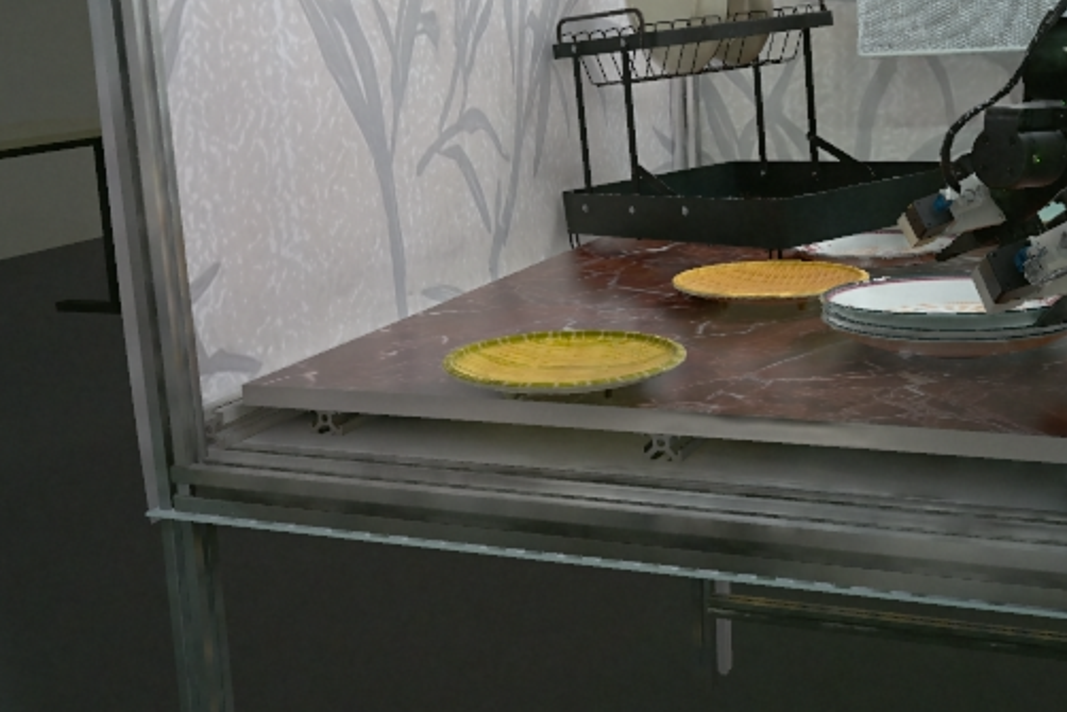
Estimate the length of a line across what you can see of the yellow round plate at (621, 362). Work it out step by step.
True size ≈ 17.2 cm
Edges: (442, 364), (679, 364)
Apparent size = 679 - 442 = 237 px
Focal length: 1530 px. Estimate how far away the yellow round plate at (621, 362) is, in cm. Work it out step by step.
Distance = focal length × true size / apparent size = 1530 × 17.2 / 237 = 111.0 cm
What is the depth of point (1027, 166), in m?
1.311
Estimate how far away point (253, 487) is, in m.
1.111
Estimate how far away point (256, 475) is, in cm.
110.9
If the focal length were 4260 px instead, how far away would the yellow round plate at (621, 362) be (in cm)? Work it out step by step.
Distance = focal length × true size / apparent size = 4260 × 17.2 / 237 = 309.2 cm
